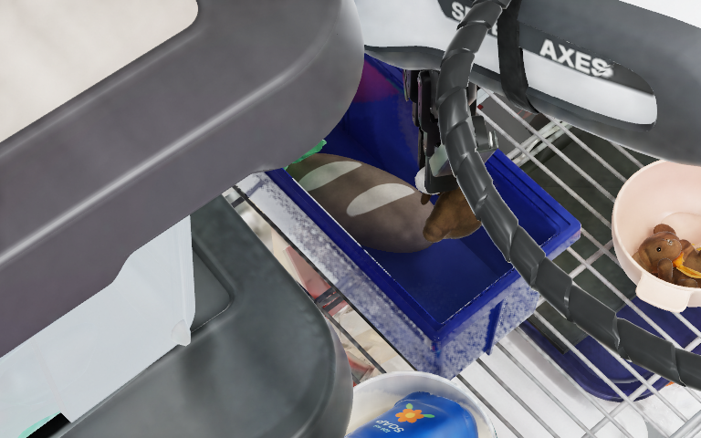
Operator: what depth is the spot at pixel (257,93) at
A: 55.8 centimeters B: 113.2 centimeters
Robot: A
Operator: How far off is the spot at pixel (299,242) from whoever took this picture?
A: 1009.6 centimeters B: 239.6 centimeters C: 116.8 centimeters D: 491.9 centimeters
Robot: C
Operator: Who's closer to the camera, the spot at pixel (590,199) or the spot at pixel (27,245)?
A: the spot at pixel (27,245) B: the spot at pixel (590,199)
Robot: A
Operator: What's the camera depth reading for the spot at pixel (276,291)?
A: 83.6 centimeters B: 50.1 centimeters
Robot: A
